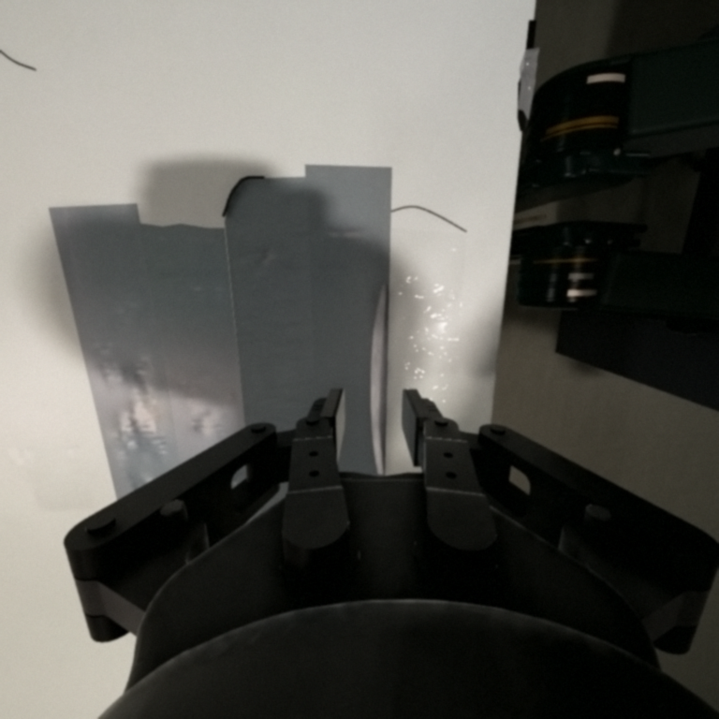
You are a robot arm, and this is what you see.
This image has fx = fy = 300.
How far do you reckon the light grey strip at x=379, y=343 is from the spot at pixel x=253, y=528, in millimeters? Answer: Approximately 141 millimeters.
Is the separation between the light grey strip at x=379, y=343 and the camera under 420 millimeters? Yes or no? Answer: yes
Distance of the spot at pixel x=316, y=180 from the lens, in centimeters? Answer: The camera is 17.2 centimeters from the spot at pixel x=316, y=180.
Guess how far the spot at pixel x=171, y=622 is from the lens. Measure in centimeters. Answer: 4.7 centimeters from the camera.
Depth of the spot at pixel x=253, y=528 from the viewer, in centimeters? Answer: Its depth is about 6.5 centimeters.
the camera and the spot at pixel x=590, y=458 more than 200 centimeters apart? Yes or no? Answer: no
